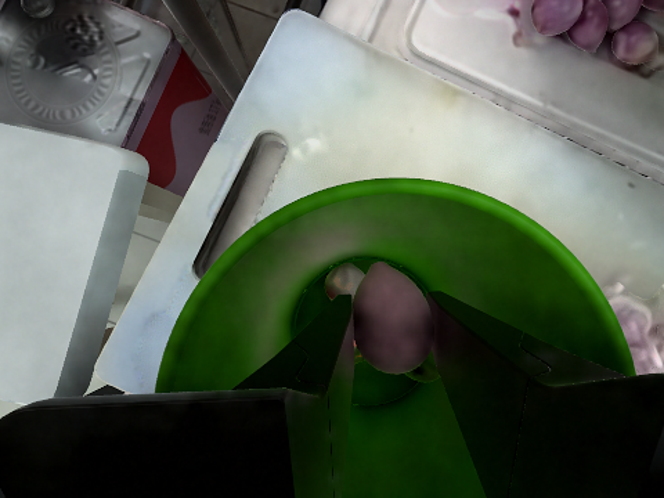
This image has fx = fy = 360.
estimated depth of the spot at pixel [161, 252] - 0.189 metres
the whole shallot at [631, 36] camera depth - 0.187 metres
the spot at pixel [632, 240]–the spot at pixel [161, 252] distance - 0.244 metres
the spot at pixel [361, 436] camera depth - 0.152 metres
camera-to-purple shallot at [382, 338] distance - 0.092 metres
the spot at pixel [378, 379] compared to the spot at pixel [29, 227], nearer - The spot at pixel [378, 379]
